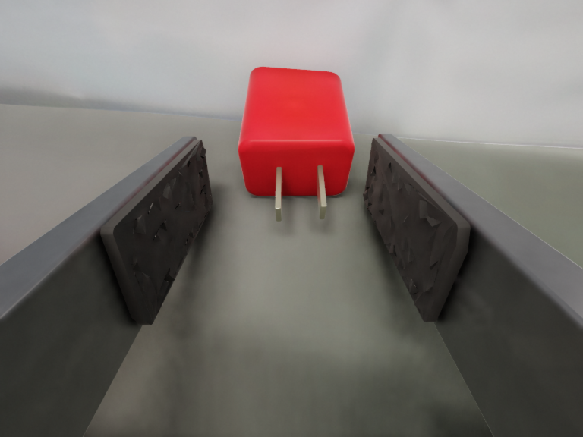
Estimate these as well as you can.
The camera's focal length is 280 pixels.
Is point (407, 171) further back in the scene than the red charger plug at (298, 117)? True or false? false
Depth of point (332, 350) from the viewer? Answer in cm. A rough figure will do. Close to 7cm.
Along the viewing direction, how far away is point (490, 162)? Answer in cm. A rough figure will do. About 11cm.
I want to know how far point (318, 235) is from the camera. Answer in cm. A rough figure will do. Approximately 9cm.
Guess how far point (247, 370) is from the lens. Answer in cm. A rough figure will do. Maybe 7cm.
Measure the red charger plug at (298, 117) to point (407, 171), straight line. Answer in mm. ~42mm
